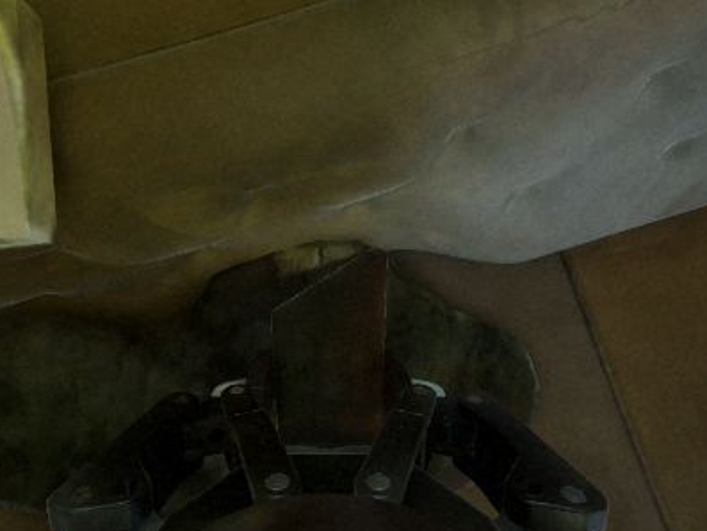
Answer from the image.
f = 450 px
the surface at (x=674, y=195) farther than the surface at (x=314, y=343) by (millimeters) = 318
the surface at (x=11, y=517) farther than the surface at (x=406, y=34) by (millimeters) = 209
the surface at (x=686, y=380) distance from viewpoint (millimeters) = 526
